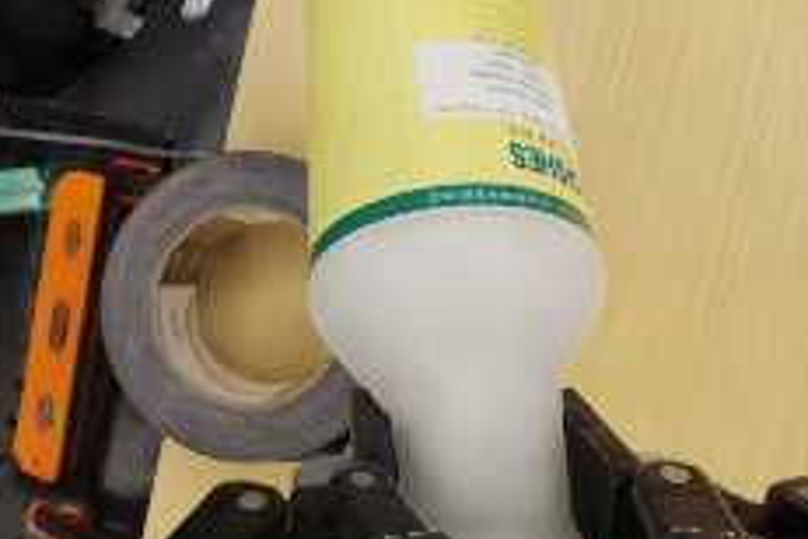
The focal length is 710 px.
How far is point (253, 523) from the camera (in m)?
0.107
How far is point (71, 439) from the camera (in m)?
0.454
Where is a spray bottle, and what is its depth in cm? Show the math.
Location: (442, 47)
Edges: (311, 245), (593, 241)
Size in the image = √((593 − 311)² + (245 − 241)²) = 282 px
Physical size ≈ 6.1 cm
Depth = focal length × physical size ÷ size in the image = 710 × 6.1 ÷ 282 = 15.4 cm
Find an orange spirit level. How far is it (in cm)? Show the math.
Location: (40, 432)
Edges: (43, 478), (94, 175)
Size in the image = √((94 − 43)² + (478 − 175)²) = 307 px
Physical size ≈ 19.3 cm
Depth = focal length × physical size ÷ size in the image = 710 × 19.3 ÷ 307 = 44.6 cm
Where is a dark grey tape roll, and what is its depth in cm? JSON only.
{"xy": [152, 232], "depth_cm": 29.7}
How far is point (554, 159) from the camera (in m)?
0.157
